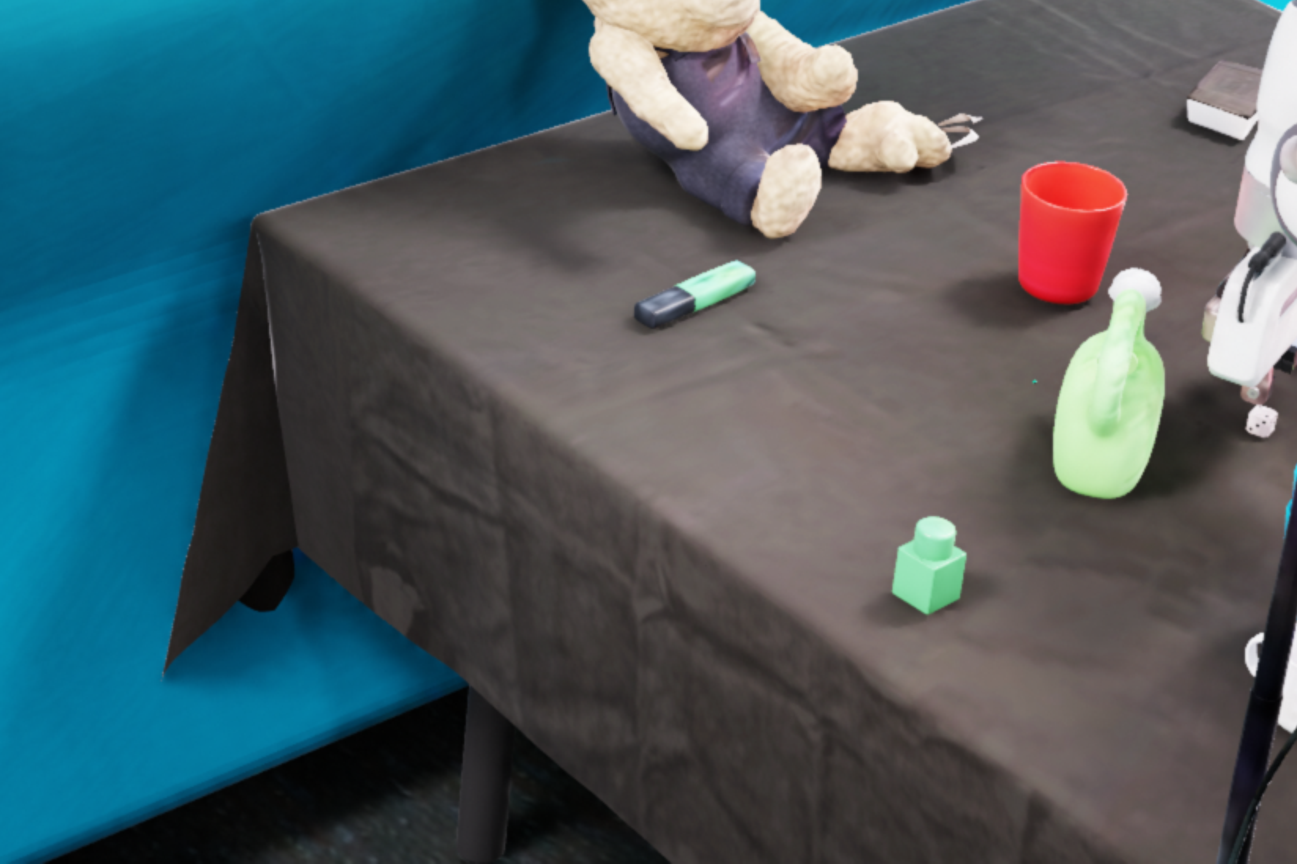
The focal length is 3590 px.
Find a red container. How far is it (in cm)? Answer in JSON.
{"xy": [1064, 257], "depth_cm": 259.0}
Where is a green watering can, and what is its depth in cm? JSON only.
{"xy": [1093, 425], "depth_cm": 235.2}
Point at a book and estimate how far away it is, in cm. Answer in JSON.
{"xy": [1223, 84], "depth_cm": 291.2}
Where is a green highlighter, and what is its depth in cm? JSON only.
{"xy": [701, 290], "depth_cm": 256.6}
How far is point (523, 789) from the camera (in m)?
2.982
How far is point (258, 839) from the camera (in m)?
2.896
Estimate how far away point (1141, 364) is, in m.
2.389
